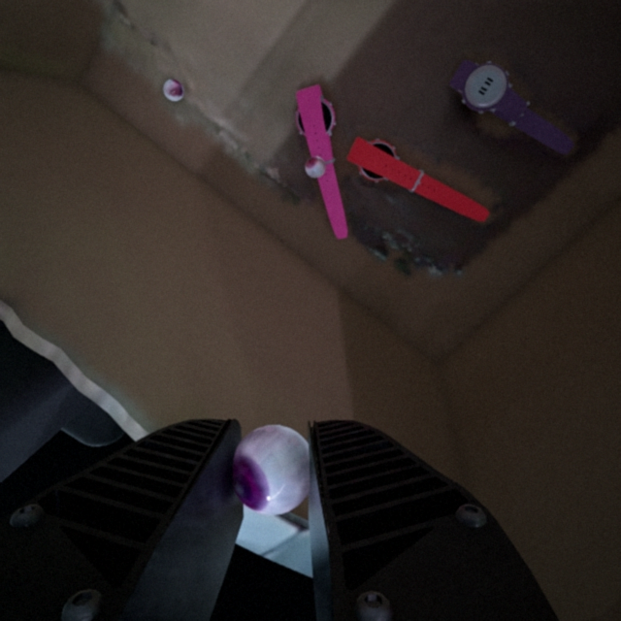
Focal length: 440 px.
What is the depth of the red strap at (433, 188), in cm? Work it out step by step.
Real span ~ 14.6 cm
Opposite edges: (351, 147), (487, 216)
Span in the image = sqrt((487 - 351)**2 + (216 - 147)**2) = 153 px
Depth = focal length * real span / span in the image = 440 * 14.6 / 153 = 42.0 cm
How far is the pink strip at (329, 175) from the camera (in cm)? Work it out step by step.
Real span ~ 14.1 cm
Opposite edges: (307, 87), (345, 237)
Span in the image = sqrt((345 - 307)**2 + (237 - 87)**2) = 155 px
Depth = focal length * real span / span in the image = 440 * 14.1 / 155 = 40.0 cm
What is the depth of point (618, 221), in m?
0.37
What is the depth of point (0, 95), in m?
0.31
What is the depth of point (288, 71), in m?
0.40
